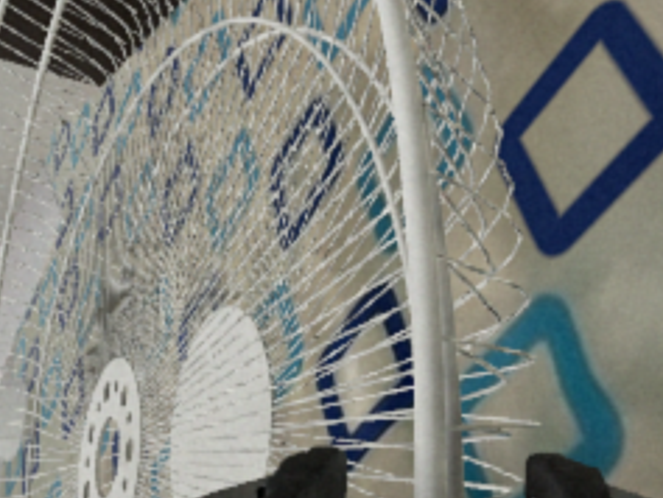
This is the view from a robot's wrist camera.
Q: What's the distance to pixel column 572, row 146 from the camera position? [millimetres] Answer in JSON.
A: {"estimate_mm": 166}
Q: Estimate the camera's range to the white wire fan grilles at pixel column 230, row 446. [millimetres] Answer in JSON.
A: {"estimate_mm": 293}
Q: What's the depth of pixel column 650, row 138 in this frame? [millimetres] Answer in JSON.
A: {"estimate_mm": 147}
